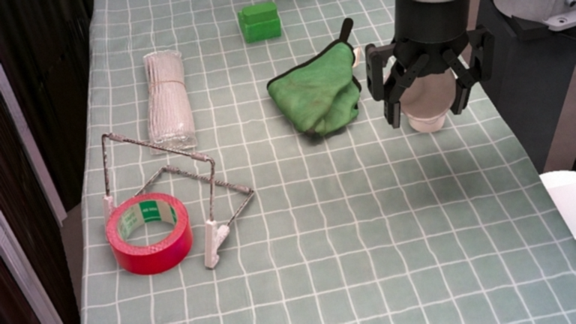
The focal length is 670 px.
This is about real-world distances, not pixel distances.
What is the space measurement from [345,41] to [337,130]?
0.158 meters

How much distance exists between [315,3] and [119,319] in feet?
2.376

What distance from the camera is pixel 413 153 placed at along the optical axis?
97.6cm

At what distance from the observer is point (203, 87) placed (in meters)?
1.113

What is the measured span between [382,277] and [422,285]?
0.160ft

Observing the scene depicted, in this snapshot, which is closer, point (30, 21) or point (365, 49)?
point (365, 49)

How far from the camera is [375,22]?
1.216 metres

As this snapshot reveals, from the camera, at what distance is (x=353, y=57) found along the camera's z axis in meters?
1.067

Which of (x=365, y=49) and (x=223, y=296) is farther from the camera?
(x=223, y=296)

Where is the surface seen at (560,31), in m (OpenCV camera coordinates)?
(0.470, -0.224, 1.155)

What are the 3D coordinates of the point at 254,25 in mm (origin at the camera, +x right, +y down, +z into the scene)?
(-58, -238, 1170)

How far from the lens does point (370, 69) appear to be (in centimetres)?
71.2

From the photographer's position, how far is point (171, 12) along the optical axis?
127.7 centimetres

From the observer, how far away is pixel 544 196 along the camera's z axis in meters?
0.898

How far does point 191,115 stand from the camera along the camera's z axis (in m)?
1.034

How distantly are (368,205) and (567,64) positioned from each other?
57.1 centimetres

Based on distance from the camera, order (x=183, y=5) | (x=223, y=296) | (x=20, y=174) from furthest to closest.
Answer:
(x=20, y=174) > (x=183, y=5) > (x=223, y=296)
